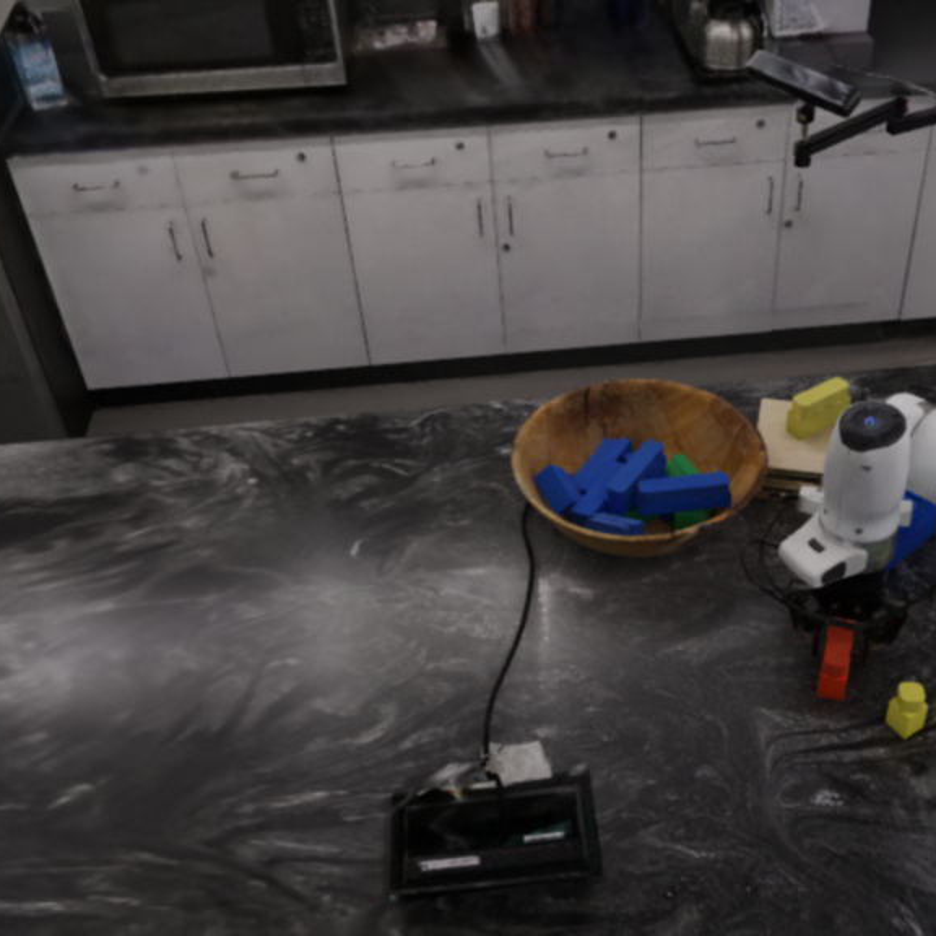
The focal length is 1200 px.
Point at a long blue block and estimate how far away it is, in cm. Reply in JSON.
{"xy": [691, 493], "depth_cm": 161.5}
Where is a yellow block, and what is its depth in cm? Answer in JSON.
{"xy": [829, 402], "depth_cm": 170.5}
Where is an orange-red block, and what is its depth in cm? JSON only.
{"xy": [829, 667], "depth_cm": 139.6}
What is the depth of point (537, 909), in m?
1.223
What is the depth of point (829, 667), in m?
1.396
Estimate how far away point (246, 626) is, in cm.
152.9
